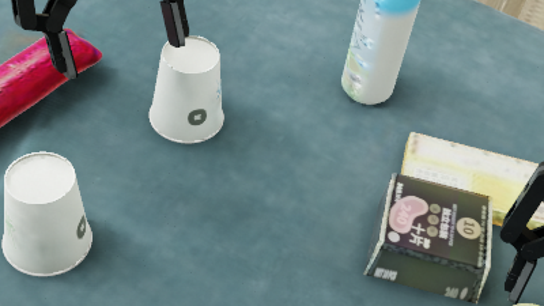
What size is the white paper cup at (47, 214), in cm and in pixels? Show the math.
Actual size ≈ 10.0 cm
Edge pixels: (47, 152), (47, 275)
Apparent size = 275 - 152 = 123 px
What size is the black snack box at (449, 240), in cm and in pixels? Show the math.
Actual size ≈ 10.1 cm
Edge pixels: (374, 222), (490, 251)
Apparent size = √((490 - 374)² + (251 - 222)²) = 120 px
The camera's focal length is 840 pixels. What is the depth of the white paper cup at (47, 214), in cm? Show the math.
Distance from the camera = focal length · actual size / apparent size = 840 · 10.0 / 123 = 68.3 cm
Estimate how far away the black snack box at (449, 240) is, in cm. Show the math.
Distance from the camera = focal length · actual size / apparent size = 840 · 10.1 / 120 = 70.7 cm
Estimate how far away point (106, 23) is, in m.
0.896
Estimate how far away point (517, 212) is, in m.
0.575
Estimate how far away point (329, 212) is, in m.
0.756
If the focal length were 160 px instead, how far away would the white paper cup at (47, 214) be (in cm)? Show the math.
Distance from the camera = focal length · actual size / apparent size = 160 · 10.0 / 123 = 13.0 cm
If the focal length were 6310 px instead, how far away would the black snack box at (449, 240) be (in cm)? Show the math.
Distance from the camera = focal length · actual size / apparent size = 6310 · 10.1 / 120 = 531.1 cm
